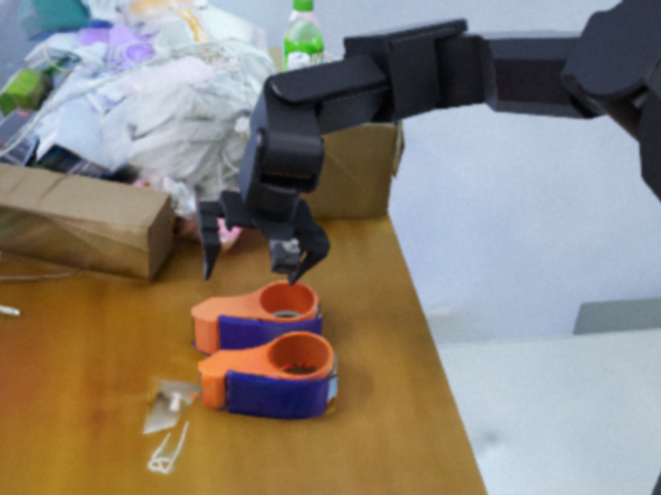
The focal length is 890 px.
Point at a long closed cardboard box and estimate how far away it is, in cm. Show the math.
Location: (70, 228)
Endpoints: (67, 265), (83, 176)
Size in the image = sqrt((83 - 67)^2 + (265 - 176)^2) = 90 px
Actual size: about 12.0 cm
Distance from the camera = focal length * actual size / size in the image = 890 * 12.0 / 90 = 118.7 cm
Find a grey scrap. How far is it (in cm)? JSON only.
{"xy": [174, 395], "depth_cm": 103.6}
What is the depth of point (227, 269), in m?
1.230
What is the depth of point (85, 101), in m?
1.303
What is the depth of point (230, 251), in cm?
126.3
